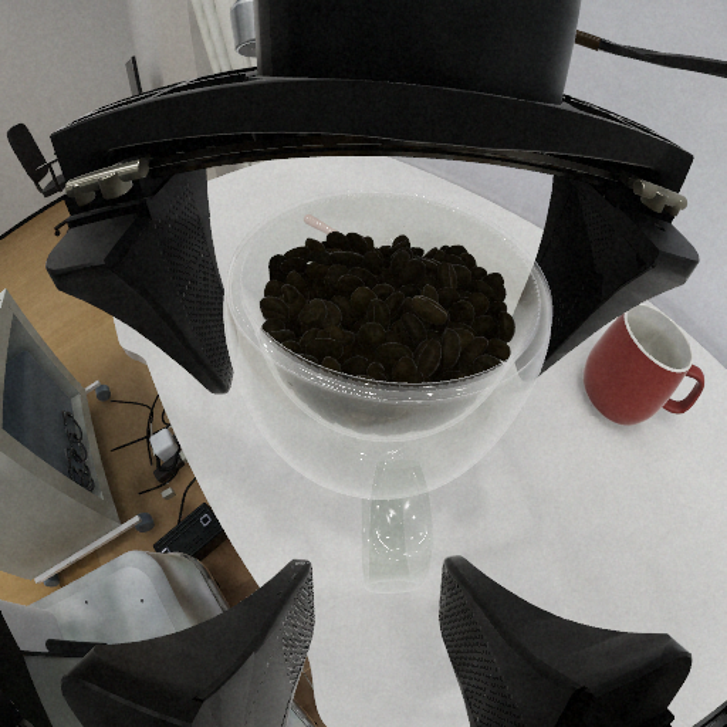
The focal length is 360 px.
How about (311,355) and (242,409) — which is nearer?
(311,355)

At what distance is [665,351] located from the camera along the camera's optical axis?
262 millimetres

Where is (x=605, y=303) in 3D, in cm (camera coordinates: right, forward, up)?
(6.2, 7.6, 1.5)

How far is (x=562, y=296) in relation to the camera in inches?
3.66

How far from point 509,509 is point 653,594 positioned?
0.162m

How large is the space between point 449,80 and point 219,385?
98 millimetres

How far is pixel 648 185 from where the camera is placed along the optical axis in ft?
0.169

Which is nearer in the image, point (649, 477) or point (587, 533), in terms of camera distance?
point (587, 533)

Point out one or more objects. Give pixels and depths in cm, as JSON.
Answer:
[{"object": "red cup", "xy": [618, 391], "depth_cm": 25.1}, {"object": "clear coffee cup", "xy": [359, 418], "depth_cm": 6.7}, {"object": "power adapter cube", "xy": [161, 443], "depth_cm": 96.8}]

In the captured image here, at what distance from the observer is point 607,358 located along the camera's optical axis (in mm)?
259

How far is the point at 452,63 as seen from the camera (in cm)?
3.1

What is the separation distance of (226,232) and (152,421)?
92.7 centimetres

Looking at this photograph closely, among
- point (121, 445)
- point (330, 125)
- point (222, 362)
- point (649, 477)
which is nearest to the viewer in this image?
point (330, 125)

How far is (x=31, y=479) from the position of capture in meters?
0.502

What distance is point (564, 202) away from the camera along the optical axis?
88 mm

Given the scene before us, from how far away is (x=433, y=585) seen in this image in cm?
20.8

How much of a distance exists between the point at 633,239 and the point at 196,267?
10.9 cm

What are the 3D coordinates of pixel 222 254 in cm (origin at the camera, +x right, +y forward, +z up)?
(-19.4, 44.9, 15.0)
